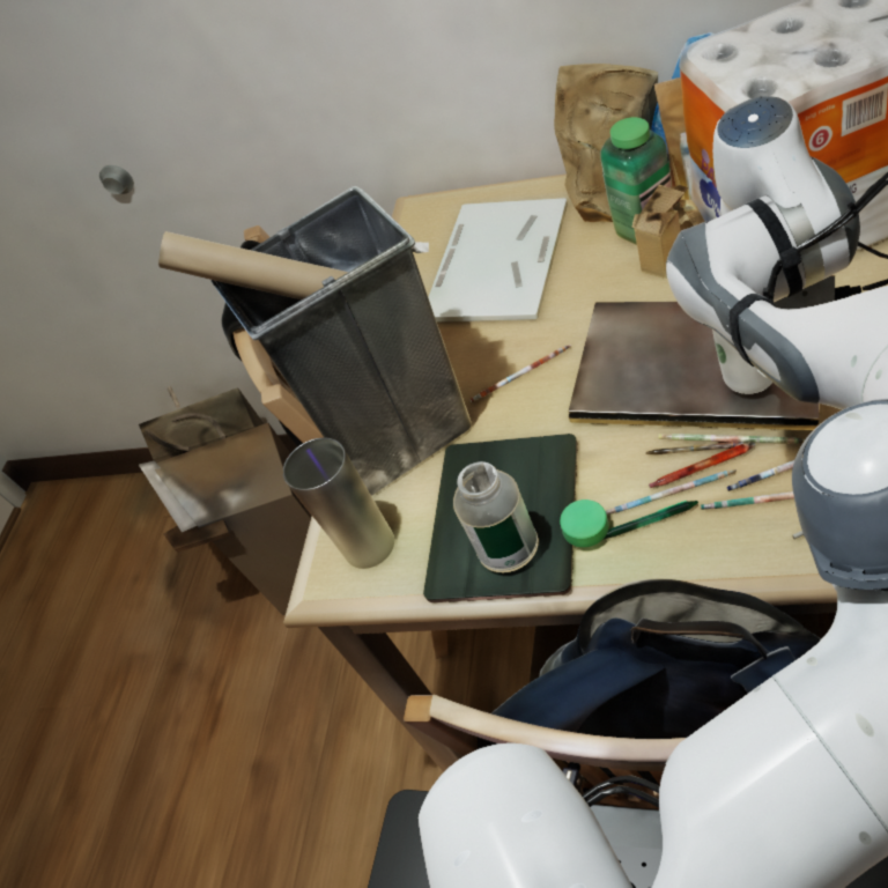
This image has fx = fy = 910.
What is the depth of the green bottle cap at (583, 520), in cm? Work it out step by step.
Physical size ~ 6.4 cm
Opposite edges: (578, 500), (590, 546)
Size in pixels = sqrt((590 - 578)**2 + (546 - 500)**2) = 48 px
Depth = focal length * physical size / size in pixels = 910 * 6.4 / 48 = 121.3 cm
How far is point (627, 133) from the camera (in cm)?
138.7
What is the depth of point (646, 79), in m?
1.464
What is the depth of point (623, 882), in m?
0.524
